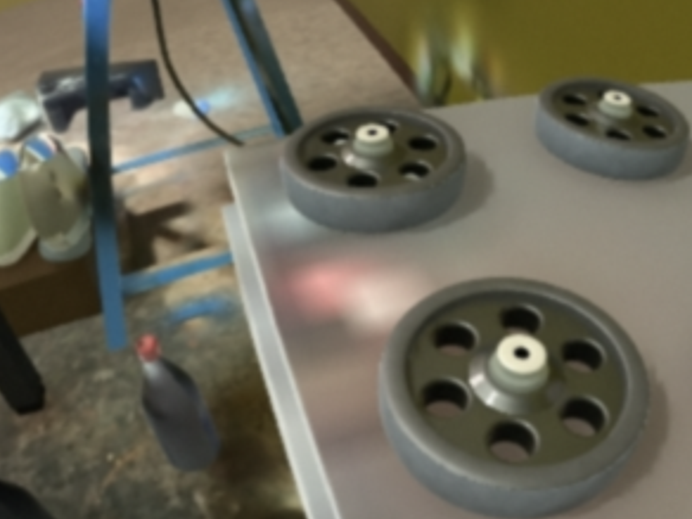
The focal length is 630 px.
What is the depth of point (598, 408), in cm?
11.9
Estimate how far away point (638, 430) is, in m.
0.11
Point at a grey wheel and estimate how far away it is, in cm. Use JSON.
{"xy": [458, 456], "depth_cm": 10.9}
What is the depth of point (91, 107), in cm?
62.4
